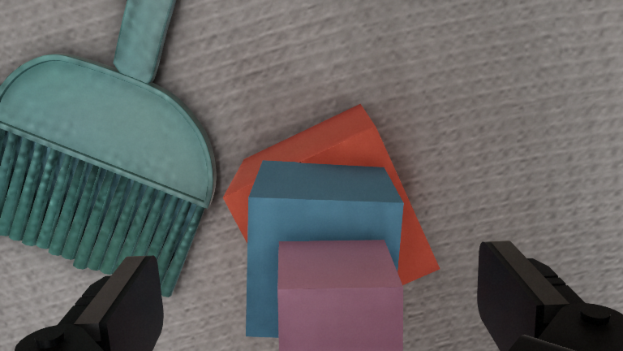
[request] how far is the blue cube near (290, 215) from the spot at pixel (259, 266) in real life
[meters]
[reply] Around 0.021 m
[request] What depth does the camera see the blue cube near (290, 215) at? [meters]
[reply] Around 0.180 m
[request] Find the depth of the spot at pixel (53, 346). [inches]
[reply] Around 4.0 in
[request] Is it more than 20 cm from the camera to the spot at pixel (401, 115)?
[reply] Yes
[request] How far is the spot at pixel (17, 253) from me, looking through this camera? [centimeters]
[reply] Around 31.1 cm
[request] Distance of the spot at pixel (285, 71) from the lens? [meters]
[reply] Around 0.286 m
